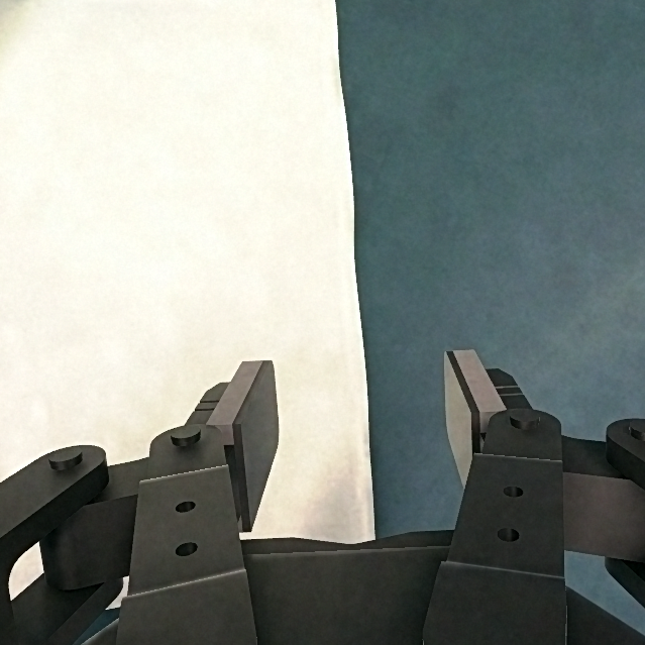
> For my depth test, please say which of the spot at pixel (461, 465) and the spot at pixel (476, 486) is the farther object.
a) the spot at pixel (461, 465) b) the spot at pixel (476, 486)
a
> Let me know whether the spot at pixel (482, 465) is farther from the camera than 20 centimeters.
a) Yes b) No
b
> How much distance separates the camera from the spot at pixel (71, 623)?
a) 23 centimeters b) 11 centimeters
b
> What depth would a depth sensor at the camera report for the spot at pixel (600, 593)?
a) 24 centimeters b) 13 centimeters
a
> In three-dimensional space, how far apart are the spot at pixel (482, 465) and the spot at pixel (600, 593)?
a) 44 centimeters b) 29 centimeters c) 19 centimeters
c
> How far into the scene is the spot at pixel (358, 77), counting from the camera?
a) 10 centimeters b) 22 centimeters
b
